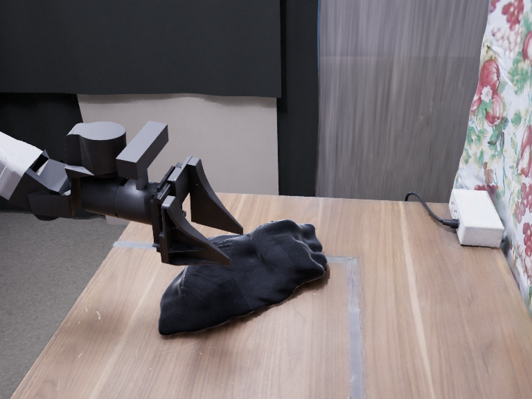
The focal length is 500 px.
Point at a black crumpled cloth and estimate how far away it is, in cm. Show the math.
Location: (253, 258)
Opposite edges: (160, 300), (320, 242)
Size in pixels = √((320 − 160)² + (300 − 242)²) = 170 px
Real size ≈ 29.6 cm
Depth = focal length × real size / size in pixels = 500 × 29.6 / 170 = 87.1 cm
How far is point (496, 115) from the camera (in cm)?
100.2
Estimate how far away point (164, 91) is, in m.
2.17
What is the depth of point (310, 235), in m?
0.92
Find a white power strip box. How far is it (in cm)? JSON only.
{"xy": [474, 222], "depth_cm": 91.3}
